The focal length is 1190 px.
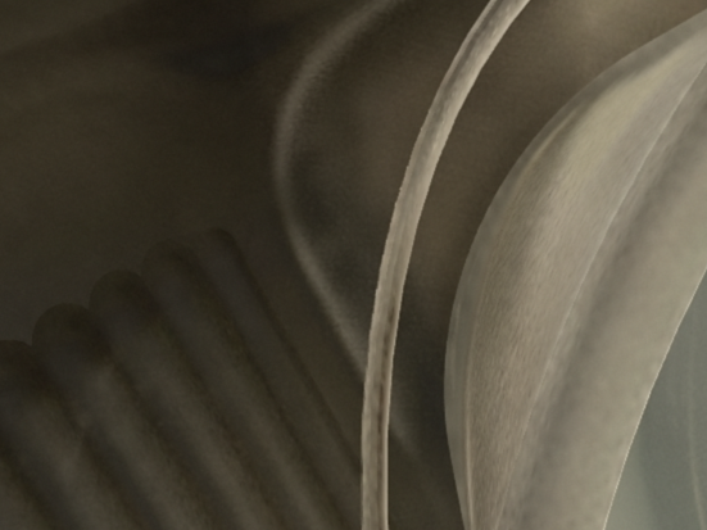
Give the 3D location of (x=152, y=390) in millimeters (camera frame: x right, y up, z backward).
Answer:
(-49, -31, -296)

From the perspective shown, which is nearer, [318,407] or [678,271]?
[678,271]

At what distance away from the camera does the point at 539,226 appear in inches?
8.68

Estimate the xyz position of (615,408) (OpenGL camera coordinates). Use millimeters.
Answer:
(25, -14, -114)

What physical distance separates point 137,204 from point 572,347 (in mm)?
207

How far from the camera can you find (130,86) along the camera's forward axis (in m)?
0.311

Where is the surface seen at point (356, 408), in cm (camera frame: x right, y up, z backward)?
(0.1, -4.1, -33.7)

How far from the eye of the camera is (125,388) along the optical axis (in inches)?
11.46

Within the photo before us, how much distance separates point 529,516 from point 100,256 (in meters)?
0.199

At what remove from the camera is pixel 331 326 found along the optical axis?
1.097 feet

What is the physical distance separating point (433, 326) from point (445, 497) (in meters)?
0.051

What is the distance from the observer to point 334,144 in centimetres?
33.0

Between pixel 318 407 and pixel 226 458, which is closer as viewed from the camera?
pixel 226 458

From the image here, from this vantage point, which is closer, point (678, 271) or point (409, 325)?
point (678, 271)

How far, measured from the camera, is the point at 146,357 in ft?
0.971

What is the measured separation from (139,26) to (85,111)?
25 millimetres

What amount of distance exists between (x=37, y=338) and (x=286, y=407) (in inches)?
2.88

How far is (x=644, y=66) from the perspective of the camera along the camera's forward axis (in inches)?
9.12

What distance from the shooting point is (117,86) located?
1.014 ft

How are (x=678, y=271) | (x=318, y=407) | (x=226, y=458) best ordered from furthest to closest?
(x=318, y=407) > (x=226, y=458) > (x=678, y=271)

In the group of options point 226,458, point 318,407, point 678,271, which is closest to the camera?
point 678,271

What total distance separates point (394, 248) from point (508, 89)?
0.472 ft

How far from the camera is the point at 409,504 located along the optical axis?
0.342m
